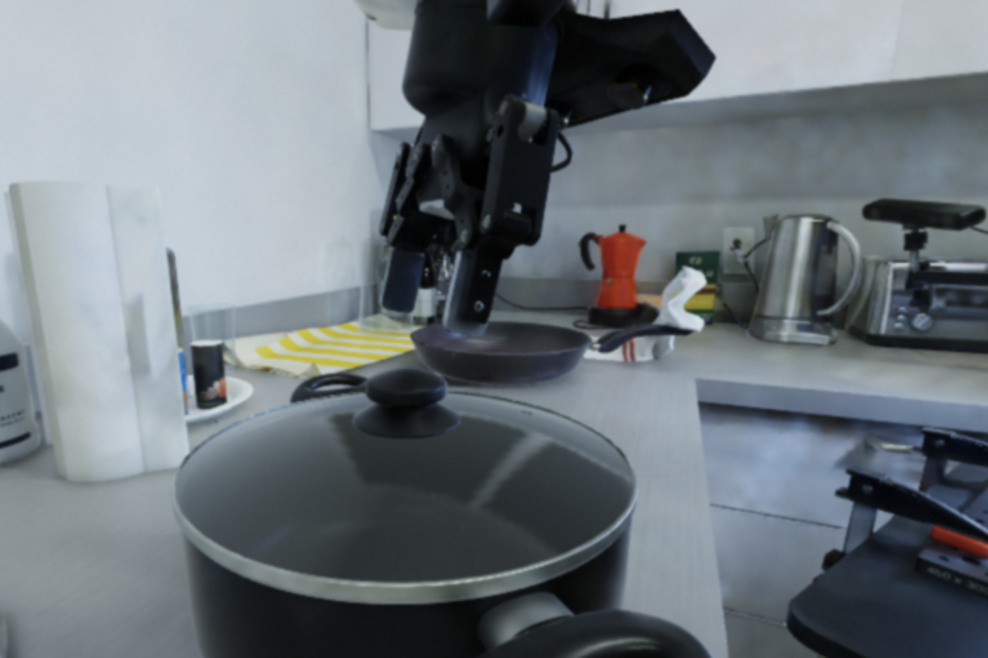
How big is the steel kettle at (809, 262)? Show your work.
Physical span ≈ 27.1 cm
Opposite edges: (798, 345), (816, 214)
Span in the image = √((816 − 798)² + (345 − 214)²) = 132 px
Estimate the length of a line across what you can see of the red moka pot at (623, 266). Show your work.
Physical span ≈ 19.1 cm
Opposite edges: (610, 233), (627, 308)
Span in the image = √((627 − 610)² + (308 − 233)²) = 77 px
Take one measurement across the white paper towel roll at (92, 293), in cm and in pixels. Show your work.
Physical span ≈ 27.9 cm
Opposite edges: (80, 183), (114, 479)
Span in the image = √((114 − 80)² + (479 − 183)²) = 298 px
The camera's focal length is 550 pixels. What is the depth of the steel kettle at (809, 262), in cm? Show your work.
Depth = focal length × physical span ÷ span in the image = 550 × 27.1 ÷ 132 = 112.9 cm
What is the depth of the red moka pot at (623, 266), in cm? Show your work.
Depth = focal length × physical span ÷ span in the image = 550 × 19.1 ÷ 77 = 136.4 cm
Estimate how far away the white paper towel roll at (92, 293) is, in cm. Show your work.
Depth = focal length × physical span ÷ span in the image = 550 × 27.9 ÷ 298 = 51.5 cm
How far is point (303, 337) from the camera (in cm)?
117.9
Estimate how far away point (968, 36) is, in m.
0.92
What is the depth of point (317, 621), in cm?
20.2
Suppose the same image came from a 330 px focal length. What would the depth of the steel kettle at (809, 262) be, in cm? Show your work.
Depth = focal length × physical span ÷ span in the image = 330 × 27.1 ÷ 132 = 67.8 cm
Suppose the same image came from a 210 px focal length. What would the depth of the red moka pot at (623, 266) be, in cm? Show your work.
Depth = focal length × physical span ÷ span in the image = 210 × 19.1 ÷ 77 = 52.1 cm
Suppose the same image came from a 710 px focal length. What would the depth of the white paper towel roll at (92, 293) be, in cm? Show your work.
Depth = focal length × physical span ÷ span in the image = 710 × 27.9 ÷ 298 = 66.5 cm
